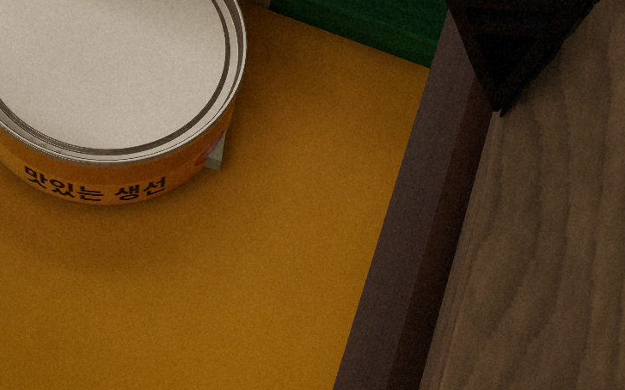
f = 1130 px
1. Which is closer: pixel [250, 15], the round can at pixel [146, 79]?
round can at pixel [146, 79]
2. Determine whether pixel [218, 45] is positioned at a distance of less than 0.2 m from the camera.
no
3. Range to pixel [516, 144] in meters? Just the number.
0.145
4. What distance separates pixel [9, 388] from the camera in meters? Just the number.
0.284
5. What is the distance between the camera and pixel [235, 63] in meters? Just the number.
0.304
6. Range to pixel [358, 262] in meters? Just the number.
0.315
